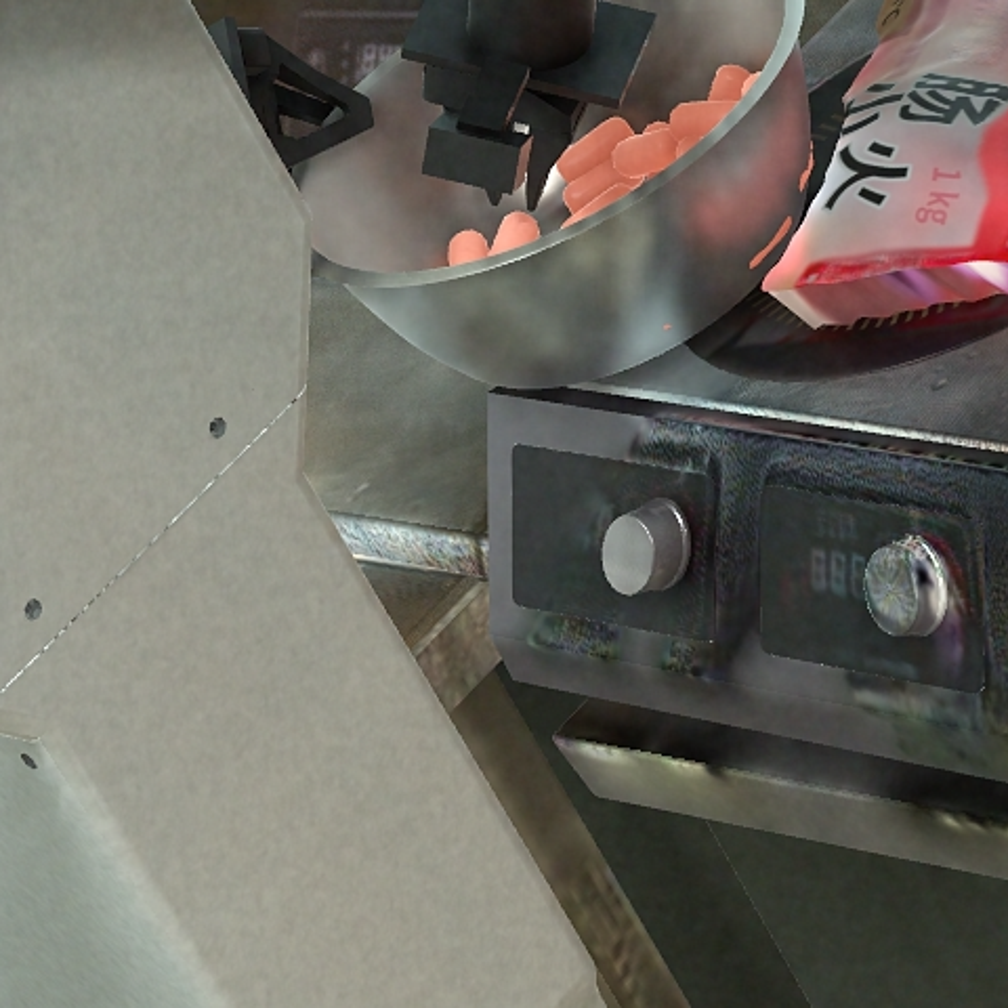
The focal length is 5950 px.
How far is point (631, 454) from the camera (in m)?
2.665
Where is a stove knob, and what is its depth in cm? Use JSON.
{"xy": [899, 605], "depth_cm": 252.1}
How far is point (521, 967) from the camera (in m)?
2.358
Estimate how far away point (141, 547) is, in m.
2.204
